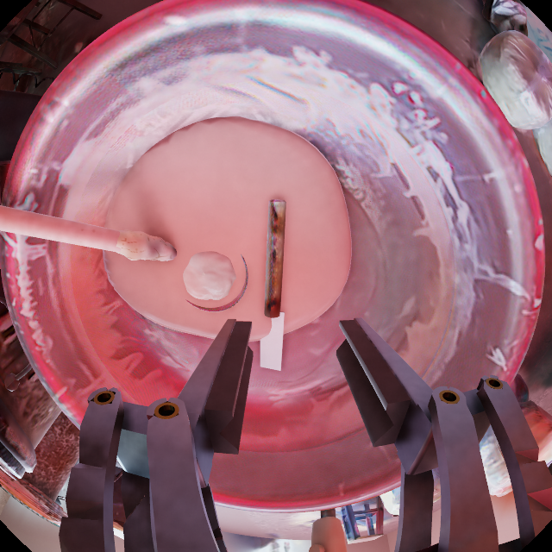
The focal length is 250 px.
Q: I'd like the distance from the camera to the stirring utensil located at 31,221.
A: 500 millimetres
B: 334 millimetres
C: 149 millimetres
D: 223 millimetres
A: C: 149 millimetres
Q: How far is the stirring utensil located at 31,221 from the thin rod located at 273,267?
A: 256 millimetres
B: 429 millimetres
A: A: 256 millimetres
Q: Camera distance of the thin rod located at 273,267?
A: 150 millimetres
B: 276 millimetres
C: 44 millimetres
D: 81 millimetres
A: B: 276 millimetres
